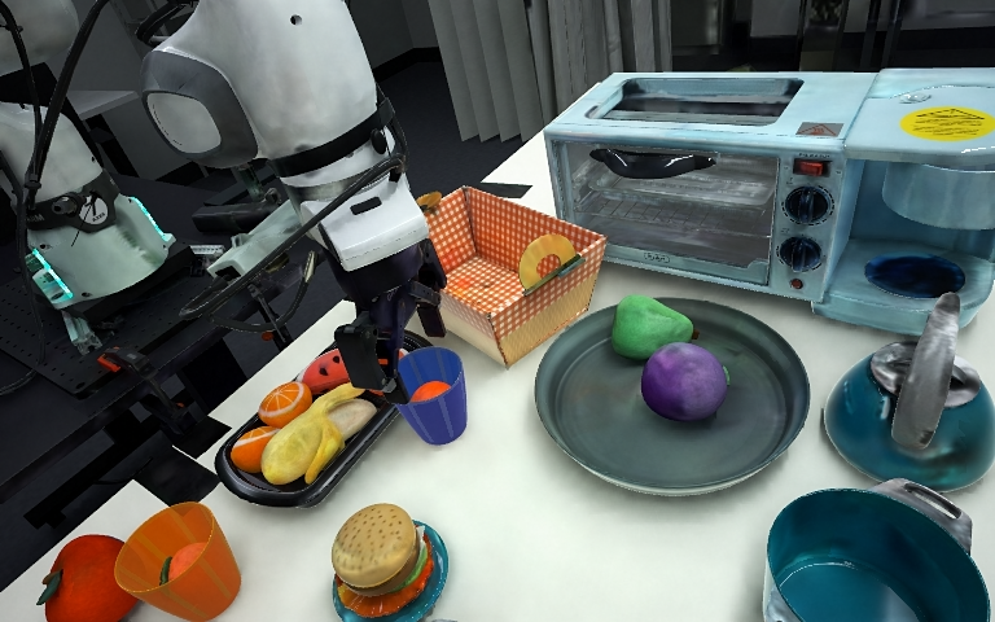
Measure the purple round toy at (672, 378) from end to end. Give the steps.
Actual size ≈ 7.5 cm
Opposite edges: (643, 367), (723, 399)
Apparent size = √((723 − 643)² + (399 − 367)²) = 86 px
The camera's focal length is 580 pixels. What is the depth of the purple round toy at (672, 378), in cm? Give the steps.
Depth = focal length × actual size ÷ apparent size = 580 × 7.5 ÷ 86 = 50.6 cm
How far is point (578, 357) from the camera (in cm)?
64.8
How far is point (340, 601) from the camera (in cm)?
47.3
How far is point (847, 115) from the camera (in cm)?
55.2
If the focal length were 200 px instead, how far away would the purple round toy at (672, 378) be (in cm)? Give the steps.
Depth = focal length × actual size ÷ apparent size = 200 × 7.5 ÷ 86 = 17.4 cm
